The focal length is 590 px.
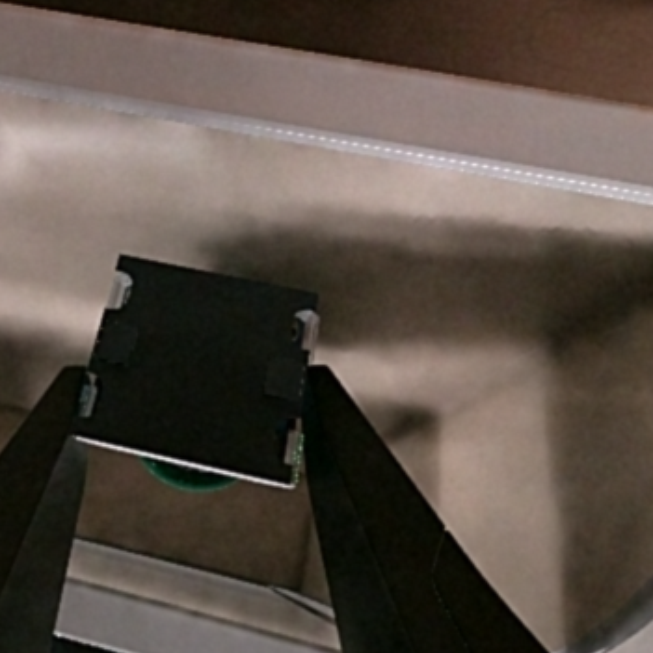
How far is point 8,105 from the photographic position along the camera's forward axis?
0.244ft

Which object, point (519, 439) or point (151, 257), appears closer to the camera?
point (151, 257)

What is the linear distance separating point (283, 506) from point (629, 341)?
0.939 feet

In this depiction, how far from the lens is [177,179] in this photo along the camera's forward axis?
0.291ft

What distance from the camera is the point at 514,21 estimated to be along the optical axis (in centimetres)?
15.7

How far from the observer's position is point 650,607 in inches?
3.84

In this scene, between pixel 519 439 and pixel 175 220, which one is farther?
pixel 519 439

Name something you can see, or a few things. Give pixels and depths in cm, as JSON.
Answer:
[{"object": "green button", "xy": [175, 354], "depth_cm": 8.7}]

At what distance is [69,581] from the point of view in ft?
0.469

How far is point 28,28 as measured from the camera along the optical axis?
0.058m

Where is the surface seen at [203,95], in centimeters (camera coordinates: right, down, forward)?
(-1.4, -2.6, 6.0)

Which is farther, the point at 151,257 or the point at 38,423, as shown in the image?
the point at 151,257

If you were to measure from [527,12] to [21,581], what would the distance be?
0.165m

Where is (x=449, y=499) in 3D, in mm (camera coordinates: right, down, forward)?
(27, 42, 169)

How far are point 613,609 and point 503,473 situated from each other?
42 mm

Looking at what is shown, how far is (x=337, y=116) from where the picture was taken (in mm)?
62

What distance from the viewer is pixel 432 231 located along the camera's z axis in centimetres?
9.6
